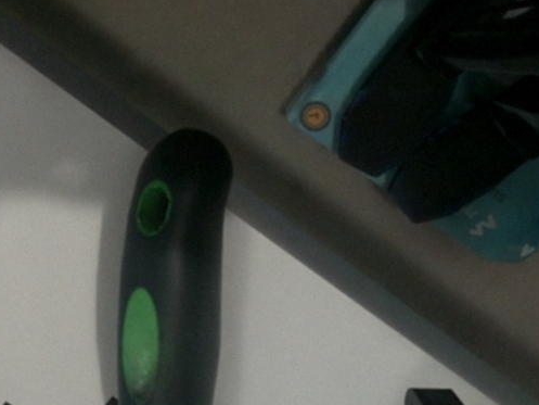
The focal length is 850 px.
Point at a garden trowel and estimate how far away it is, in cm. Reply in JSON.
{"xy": [191, 230], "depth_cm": 22.7}
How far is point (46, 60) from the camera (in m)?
0.262
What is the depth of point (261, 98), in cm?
102.2
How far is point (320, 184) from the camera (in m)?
1.047
